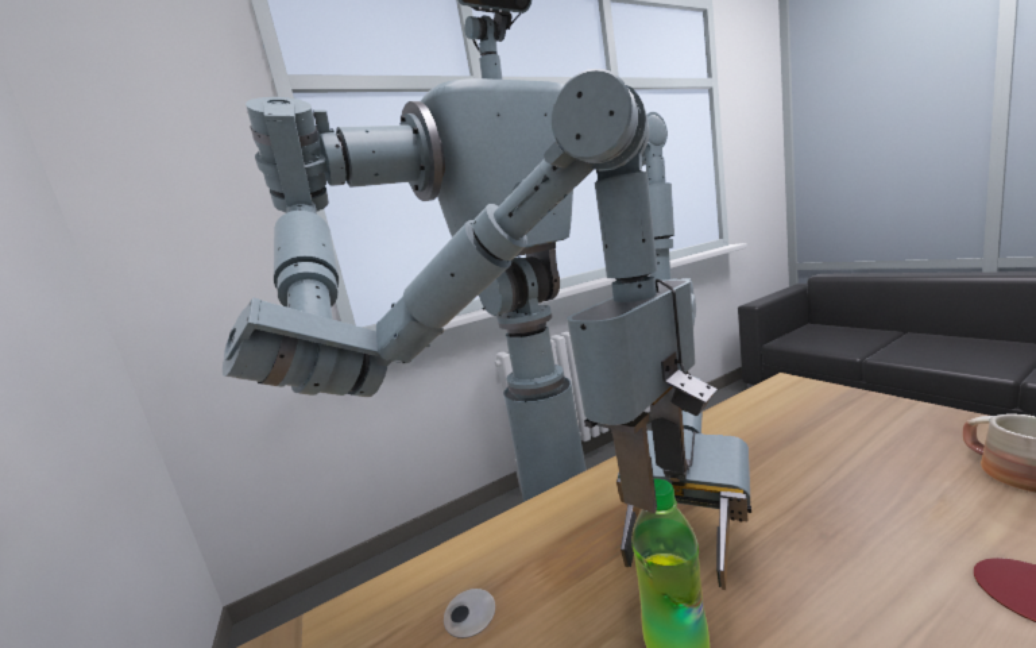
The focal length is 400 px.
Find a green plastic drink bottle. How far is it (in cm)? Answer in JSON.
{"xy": [657, 546], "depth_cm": 37.4}
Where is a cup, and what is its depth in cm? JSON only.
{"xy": [1000, 452], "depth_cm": 55.8}
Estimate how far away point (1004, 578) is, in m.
0.44
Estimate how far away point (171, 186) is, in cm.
128.0
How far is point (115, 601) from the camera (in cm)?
93.8
